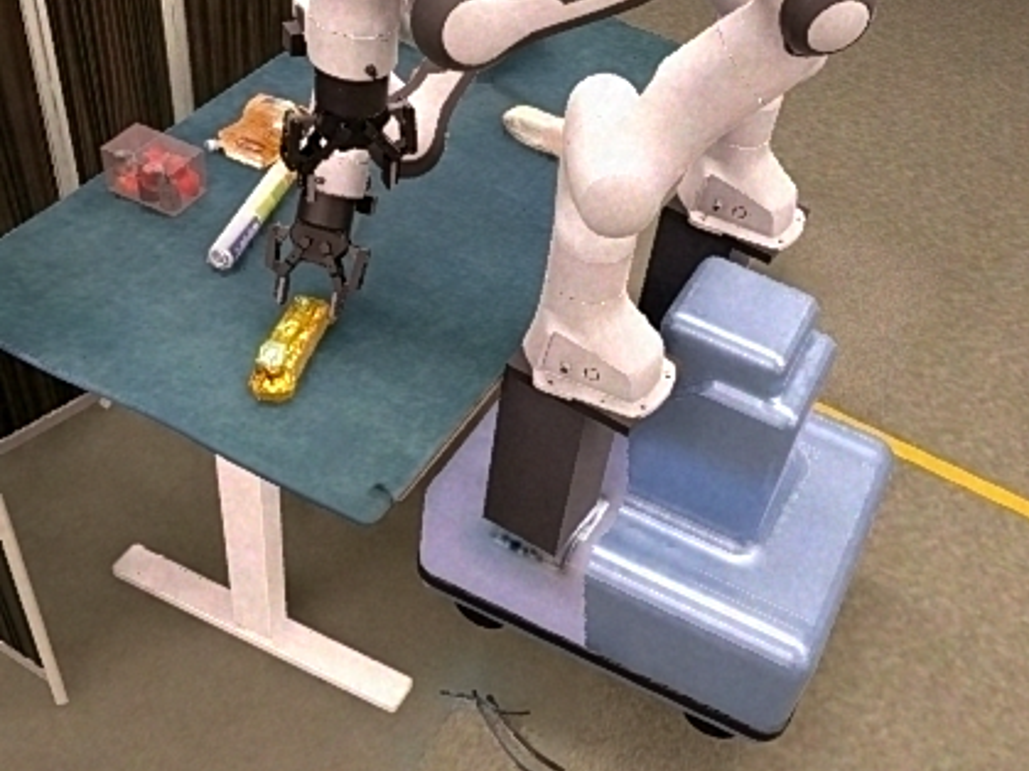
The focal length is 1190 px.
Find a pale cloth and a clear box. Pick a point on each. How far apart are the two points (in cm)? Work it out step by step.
Pale cloth: at (536, 133), depth ≈ 205.3 cm
Clear box: at (160, 178), depth ≈ 172.8 cm
Gap in the image plane ≈ 54.7 cm
Depth gap = 205.3 − 172.8 = 32.5 cm
Distance = √(gap in the image plane² + depth gap²) = √(54.7² + 32.5²) = 63.6 cm
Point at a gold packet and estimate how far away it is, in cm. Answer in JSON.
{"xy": [295, 335], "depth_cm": 159.7}
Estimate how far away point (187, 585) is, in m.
2.19
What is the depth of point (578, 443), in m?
1.73
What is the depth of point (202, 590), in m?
2.19
